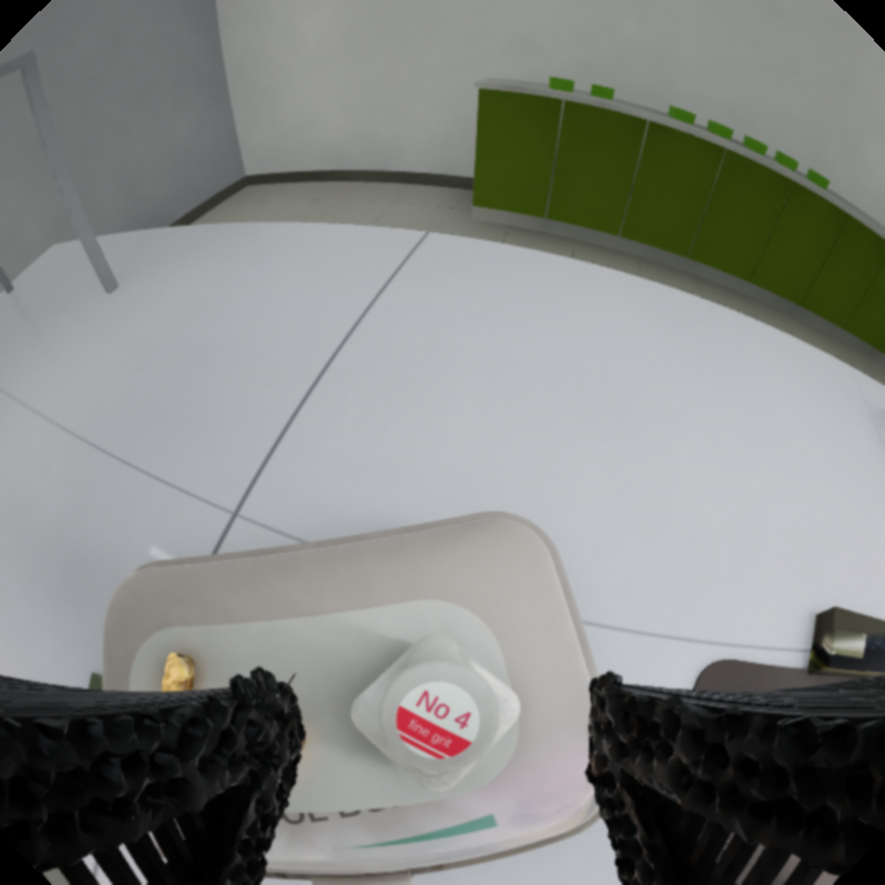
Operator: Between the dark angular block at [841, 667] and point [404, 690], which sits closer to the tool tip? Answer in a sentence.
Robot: The closer one is point [404, 690].
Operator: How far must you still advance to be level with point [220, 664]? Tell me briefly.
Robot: Estimated 88 millimetres.
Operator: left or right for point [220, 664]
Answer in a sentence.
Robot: Pretty sure it's left.
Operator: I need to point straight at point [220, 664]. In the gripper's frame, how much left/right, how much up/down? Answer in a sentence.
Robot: The in-plane displacement from the gripper axis to point [220, 664] amounts to 98 millimetres to the left and 43 millimetres down.
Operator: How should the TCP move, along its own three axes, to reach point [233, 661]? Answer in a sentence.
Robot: It's 91 millimetres to the left, 41 millimetres down and 90 millimetres forward in the gripper's frame.
